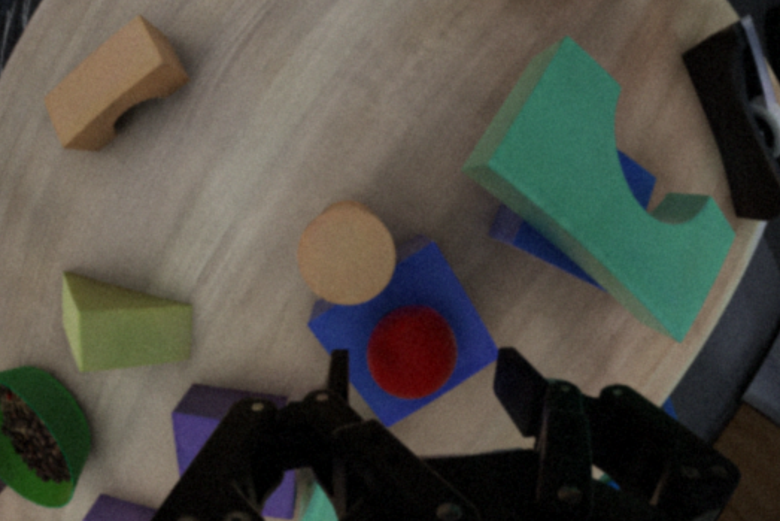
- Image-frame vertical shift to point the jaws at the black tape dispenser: up
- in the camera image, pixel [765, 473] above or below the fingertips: below
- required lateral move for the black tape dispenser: right
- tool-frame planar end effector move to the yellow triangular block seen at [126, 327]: 159 mm to the left, then 1 mm up
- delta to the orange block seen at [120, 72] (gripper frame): 150 mm to the left, then 141 mm up, then 32 mm forward
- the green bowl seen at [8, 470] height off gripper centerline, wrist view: 134 mm down
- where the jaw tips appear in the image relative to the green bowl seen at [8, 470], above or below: above
